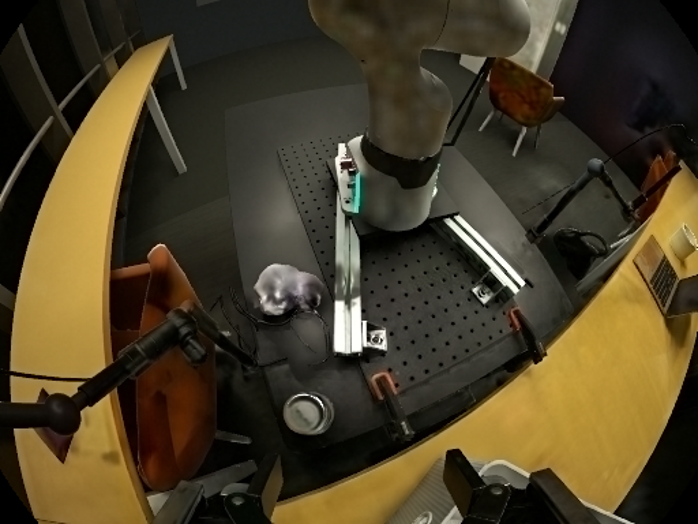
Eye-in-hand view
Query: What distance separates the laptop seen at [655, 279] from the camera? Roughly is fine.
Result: about 50 centimeters
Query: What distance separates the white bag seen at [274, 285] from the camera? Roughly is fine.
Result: about 42 centimeters
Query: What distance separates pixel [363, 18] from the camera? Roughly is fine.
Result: about 19 centimeters
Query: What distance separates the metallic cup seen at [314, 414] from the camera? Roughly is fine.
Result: about 28 centimeters
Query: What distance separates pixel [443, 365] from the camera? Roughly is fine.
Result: about 39 centimeters
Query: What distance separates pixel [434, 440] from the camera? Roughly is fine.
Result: about 35 centimeters
